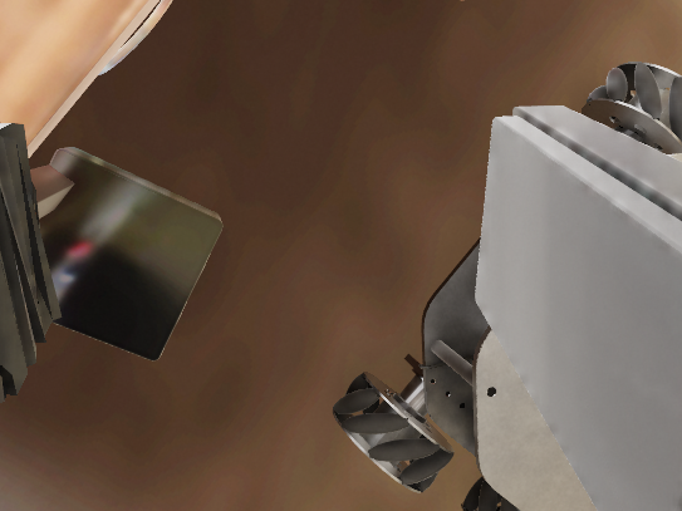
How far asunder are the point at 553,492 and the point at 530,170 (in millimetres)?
830

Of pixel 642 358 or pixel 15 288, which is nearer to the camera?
pixel 642 358

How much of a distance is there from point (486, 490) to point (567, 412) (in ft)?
3.492

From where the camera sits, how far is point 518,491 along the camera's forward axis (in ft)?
2.579

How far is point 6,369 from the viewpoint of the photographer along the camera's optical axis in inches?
2.71

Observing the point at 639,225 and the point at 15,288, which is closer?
the point at 639,225

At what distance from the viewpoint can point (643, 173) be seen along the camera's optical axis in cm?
5.4

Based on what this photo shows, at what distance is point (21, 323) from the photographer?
73mm

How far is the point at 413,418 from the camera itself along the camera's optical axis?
92.4 centimetres

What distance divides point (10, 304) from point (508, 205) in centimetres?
5.9

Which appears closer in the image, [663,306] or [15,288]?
[663,306]

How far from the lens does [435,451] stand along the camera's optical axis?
34.95 inches

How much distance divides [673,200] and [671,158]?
12mm

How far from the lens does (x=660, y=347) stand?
0.046m

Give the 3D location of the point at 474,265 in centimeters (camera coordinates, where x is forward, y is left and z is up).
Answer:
(88.7, -18.9, -1.3)

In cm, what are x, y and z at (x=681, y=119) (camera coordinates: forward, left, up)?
(88.6, -48.4, 19.5)

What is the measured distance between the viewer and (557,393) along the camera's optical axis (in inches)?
2.51

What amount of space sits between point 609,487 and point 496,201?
36 mm

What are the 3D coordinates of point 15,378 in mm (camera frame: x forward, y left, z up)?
(70, 38, -14)

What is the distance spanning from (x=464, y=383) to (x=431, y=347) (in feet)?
0.267

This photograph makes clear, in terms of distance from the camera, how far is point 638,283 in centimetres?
4.8
